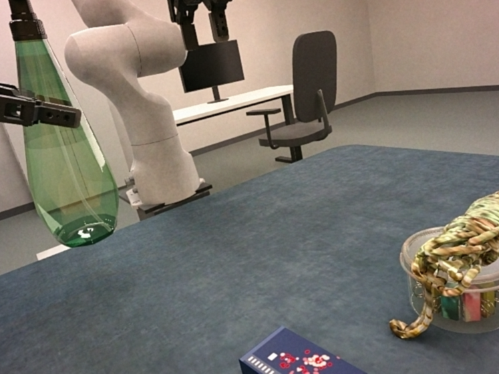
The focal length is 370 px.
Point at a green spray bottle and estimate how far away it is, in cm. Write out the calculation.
Pixel: (75, 169)
Edge pixels: (28, 40), (91, 245)
Apparent span = √((91 - 28)² + (245 - 40)²) = 214 px
Actual span ≈ 23.5 cm
Depth = focal length × actual span / apparent span = 370 × 23.5 / 214 = 40.6 cm
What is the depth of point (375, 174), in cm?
77.3
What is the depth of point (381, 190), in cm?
68.6
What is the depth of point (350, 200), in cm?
67.3
